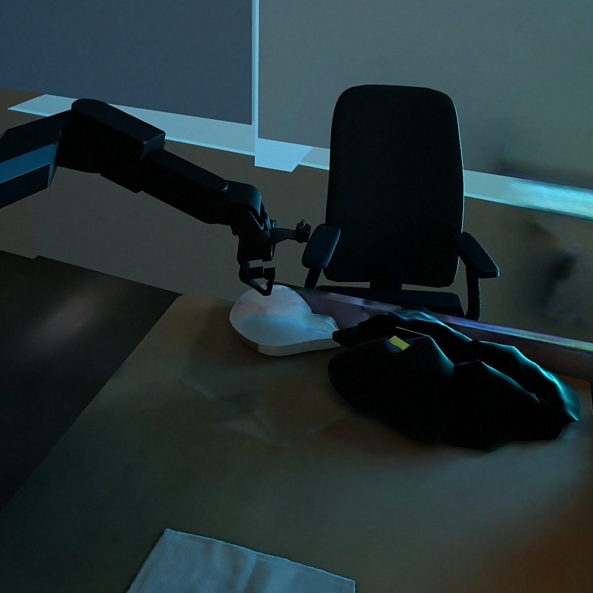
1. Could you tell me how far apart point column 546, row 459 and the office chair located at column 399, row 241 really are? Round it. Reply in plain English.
3ft or so.
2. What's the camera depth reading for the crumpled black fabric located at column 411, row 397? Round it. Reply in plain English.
4ft, roughly.
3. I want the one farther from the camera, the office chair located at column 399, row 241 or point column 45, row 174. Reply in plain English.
My answer is the office chair located at column 399, row 241.
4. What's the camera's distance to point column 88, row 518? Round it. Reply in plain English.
The depth is 3ft.
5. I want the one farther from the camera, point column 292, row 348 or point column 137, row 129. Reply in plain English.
That would be point column 292, row 348.
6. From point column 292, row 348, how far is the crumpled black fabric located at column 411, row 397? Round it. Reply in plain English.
That's roughly 1ft.
